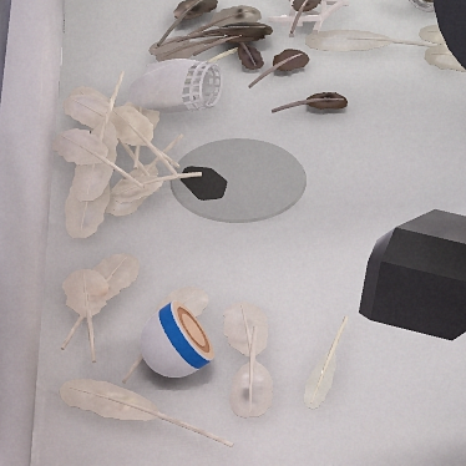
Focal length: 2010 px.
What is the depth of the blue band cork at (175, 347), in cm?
74.7
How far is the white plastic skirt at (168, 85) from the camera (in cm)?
91.8
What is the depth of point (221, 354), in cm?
76.7
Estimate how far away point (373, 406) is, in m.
0.748
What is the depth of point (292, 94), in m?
0.901
